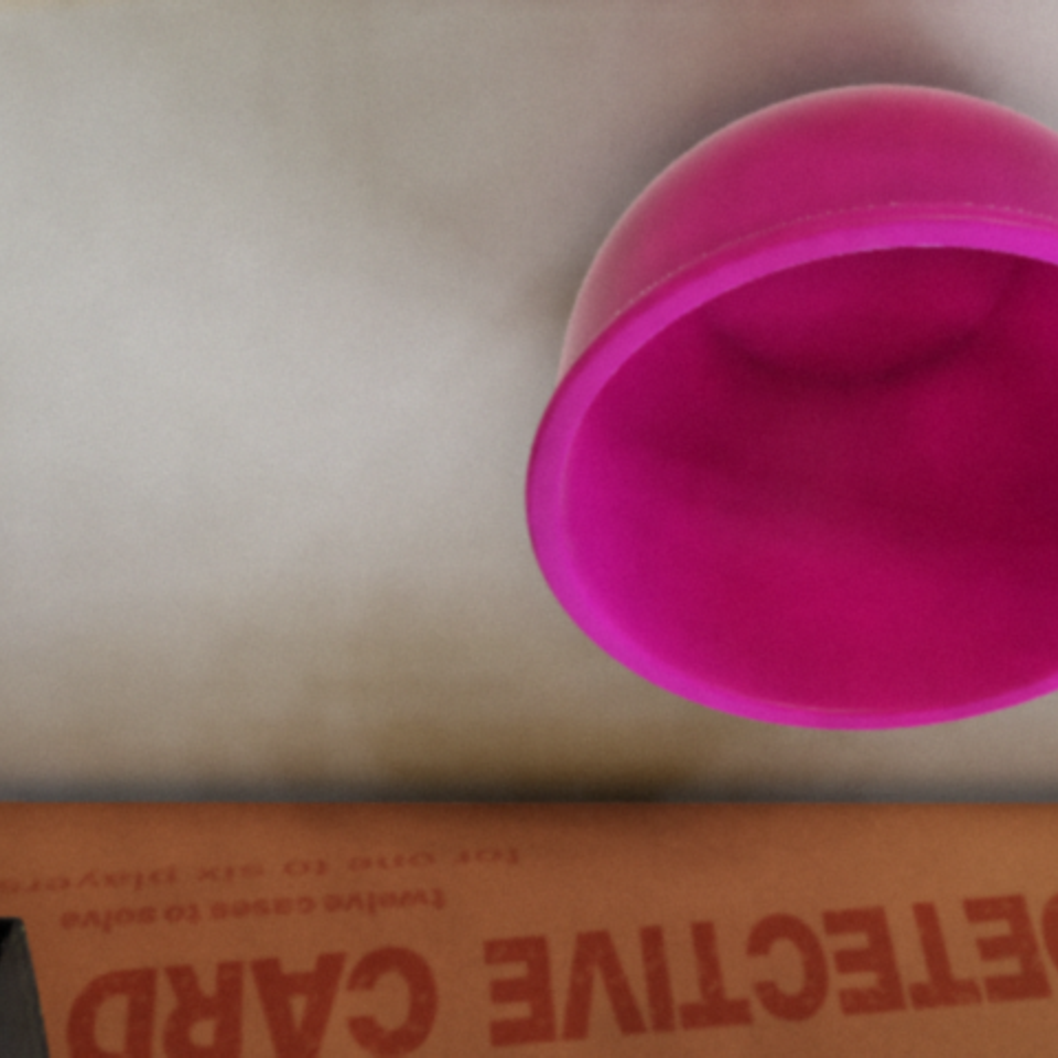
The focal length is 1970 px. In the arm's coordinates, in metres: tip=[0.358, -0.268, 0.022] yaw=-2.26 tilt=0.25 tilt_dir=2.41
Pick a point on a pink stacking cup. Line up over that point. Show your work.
Pink stacking cup: at (909, 371)
Where the gripper would land: (625, 498)
Offset right in the picture: about 0.028 m
Offset up in the picture: about -0.001 m
Picture right, in the arm's axes = (cos(yaw), sin(yaw)) = (cos(-2.26), sin(-2.26)) = (-0.636, -0.772)
Picture up, in the arm's axes = (-sin(yaw), cos(yaw)) = (0.772, -0.636)
Move = offset right * picture right + offset up * picture up = 0.028 * (-0.636, -0.772) + (-0.001) * (0.772, -0.636) = (-0.019, -0.021) m
Goal = tip + move = (0.358, -0.268) + (-0.019, -0.021) = (0.339, -0.289) m
Length of the move = sqrt((-0.019)^2 + (-0.021)^2) = 0.028 m
Lined up already (within 0.02 m)? 0.028 >= 0.02, so no
